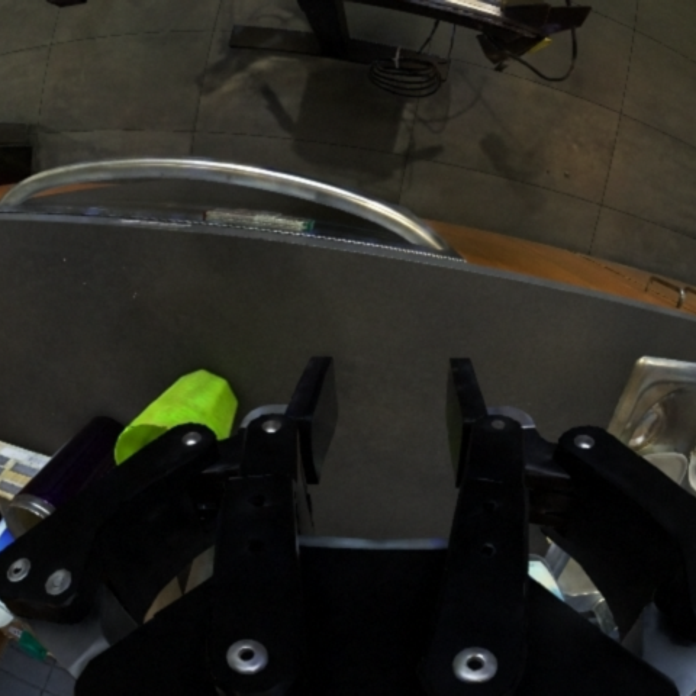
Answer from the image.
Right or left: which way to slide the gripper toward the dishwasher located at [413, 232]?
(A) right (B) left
A
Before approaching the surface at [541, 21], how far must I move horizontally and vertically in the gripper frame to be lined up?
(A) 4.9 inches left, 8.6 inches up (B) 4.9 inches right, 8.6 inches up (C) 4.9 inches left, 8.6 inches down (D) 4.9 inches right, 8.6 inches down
B
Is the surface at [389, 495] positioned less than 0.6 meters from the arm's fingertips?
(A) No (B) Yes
B
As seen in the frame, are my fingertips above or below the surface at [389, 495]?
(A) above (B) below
A
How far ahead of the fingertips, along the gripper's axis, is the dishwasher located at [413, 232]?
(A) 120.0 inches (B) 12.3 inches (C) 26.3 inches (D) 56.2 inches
B
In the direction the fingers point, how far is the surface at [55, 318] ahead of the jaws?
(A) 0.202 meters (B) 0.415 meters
A
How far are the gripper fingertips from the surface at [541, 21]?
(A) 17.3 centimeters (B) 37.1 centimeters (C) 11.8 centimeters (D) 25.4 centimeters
B
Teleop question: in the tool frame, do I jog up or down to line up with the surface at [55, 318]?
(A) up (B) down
B
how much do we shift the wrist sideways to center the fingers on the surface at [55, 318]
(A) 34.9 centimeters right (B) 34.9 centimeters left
B
